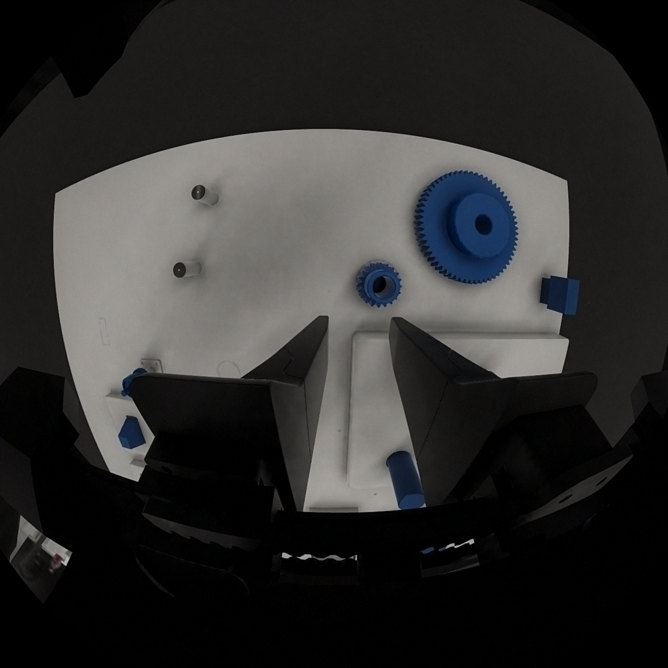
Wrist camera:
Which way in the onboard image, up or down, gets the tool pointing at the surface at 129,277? That's a move up.
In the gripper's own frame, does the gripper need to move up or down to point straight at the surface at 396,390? You'd move down.
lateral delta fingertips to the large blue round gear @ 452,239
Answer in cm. Looks like 4.9 cm to the right.
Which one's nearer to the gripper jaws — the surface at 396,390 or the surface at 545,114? the surface at 396,390
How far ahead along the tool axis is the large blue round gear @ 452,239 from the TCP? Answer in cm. 3.2 cm more.
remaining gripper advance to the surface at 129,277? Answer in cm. Still 3.6 cm.
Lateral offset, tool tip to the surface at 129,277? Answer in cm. Something like 13.9 cm to the left.
